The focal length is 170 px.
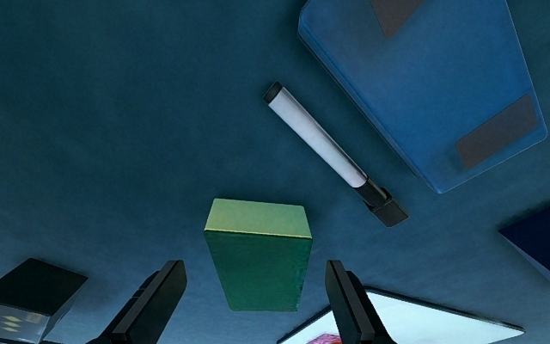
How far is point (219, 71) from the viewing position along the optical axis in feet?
0.256

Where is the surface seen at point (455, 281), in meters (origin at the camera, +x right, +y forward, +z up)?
(0.193, 0.177, -0.117)

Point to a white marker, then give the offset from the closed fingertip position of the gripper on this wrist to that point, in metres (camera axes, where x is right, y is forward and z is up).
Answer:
[357,178], offset (0.059, -0.012, 0.055)

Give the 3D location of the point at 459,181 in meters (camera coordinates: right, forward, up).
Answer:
(0.090, 0.081, -0.005)

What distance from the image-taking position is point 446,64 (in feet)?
0.184

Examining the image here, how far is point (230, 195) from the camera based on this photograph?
0.385ft

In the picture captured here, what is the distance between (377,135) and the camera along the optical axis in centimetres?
9.4

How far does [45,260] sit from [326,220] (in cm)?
26.9

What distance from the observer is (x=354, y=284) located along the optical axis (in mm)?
85

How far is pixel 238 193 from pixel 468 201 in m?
0.165

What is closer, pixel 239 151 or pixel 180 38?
pixel 180 38

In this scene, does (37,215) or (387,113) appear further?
(37,215)

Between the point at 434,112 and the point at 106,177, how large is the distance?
0.594ft

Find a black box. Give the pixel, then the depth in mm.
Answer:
(56, 290), 155 mm

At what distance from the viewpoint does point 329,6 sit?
0.161 feet

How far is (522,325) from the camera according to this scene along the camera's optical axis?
240mm

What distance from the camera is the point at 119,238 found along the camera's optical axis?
0.143 m

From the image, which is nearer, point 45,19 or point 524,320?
point 45,19

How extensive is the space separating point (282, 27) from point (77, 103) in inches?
4.31
